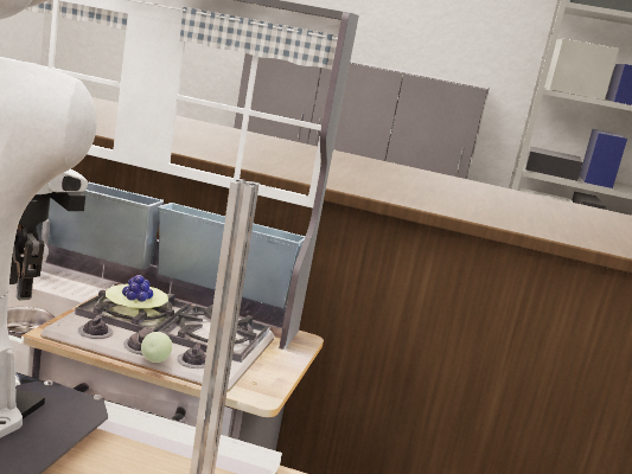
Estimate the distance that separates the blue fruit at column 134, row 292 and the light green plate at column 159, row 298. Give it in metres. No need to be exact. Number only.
0.05
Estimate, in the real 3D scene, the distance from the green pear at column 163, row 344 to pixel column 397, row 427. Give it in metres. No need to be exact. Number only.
0.57
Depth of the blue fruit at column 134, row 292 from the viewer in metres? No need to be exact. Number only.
1.15
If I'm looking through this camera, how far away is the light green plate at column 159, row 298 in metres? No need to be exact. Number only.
1.18
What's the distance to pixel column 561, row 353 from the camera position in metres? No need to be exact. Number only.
1.28
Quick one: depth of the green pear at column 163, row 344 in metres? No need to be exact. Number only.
1.00
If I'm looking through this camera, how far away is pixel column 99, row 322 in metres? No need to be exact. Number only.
1.07
